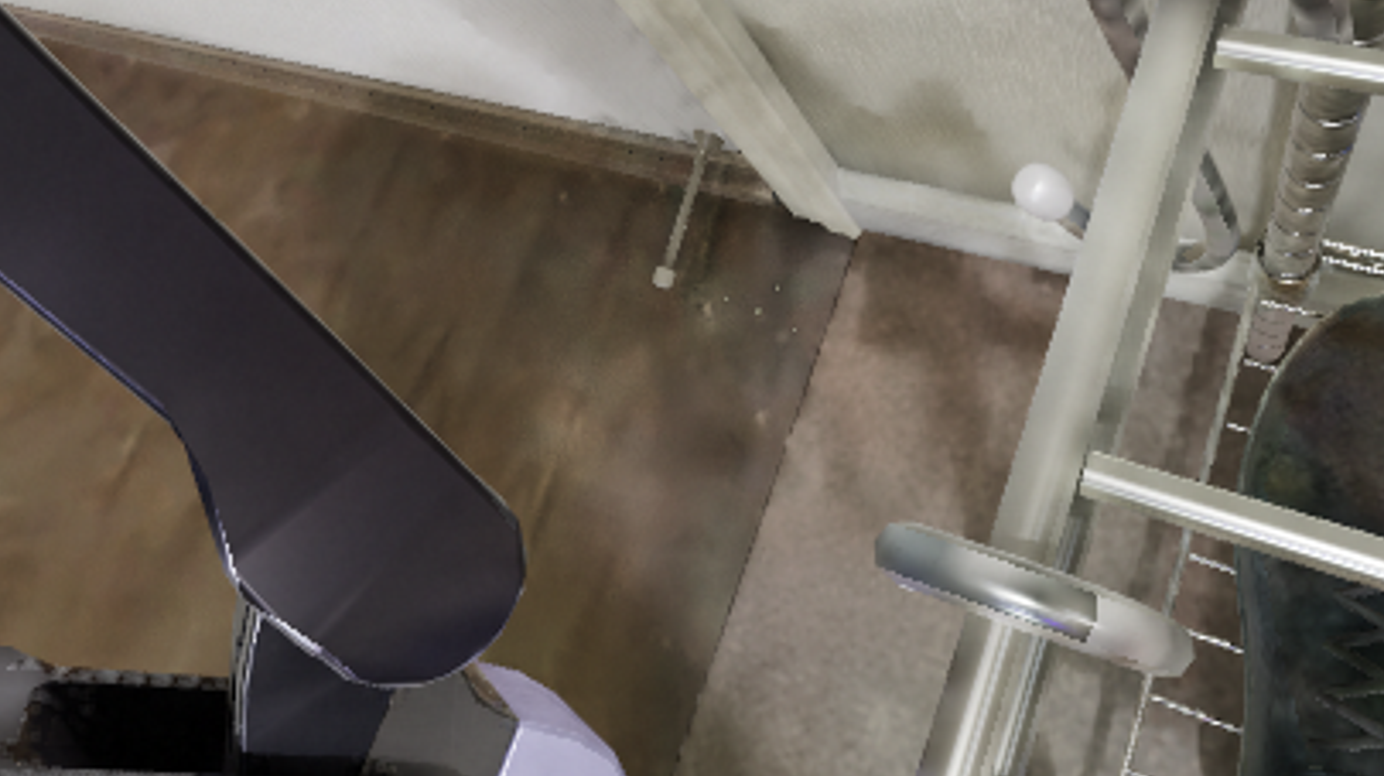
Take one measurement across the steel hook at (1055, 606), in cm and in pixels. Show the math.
Physical size ~ 2.2 cm
Edges: (874, 540), (1195, 657)
Apparent size = sqrt((1195 - 874)**2 + (657 - 540)**2) = 342 px
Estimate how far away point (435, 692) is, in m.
0.071
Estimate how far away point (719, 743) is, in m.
0.644
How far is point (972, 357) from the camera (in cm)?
67.9
